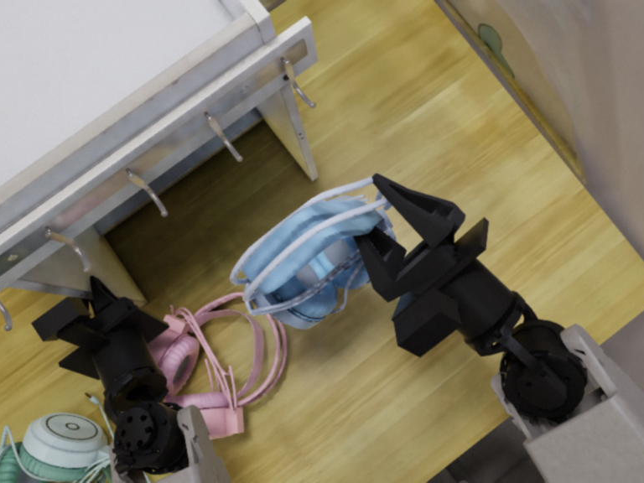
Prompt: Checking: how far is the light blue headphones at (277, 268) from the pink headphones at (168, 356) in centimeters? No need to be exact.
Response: ~30 cm.

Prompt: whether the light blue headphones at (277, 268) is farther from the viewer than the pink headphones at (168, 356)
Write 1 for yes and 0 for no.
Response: 0

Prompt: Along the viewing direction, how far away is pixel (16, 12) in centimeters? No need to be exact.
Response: ~49 cm.

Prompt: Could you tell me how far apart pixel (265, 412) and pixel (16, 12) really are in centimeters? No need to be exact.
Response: ~55 cm.

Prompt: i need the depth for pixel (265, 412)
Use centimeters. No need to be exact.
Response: ~73 cm.

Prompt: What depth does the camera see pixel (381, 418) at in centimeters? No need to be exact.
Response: ~72 cm.

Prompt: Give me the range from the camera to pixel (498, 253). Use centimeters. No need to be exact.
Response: ~75 cm.

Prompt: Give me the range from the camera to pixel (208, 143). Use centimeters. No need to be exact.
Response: ~79 cm.

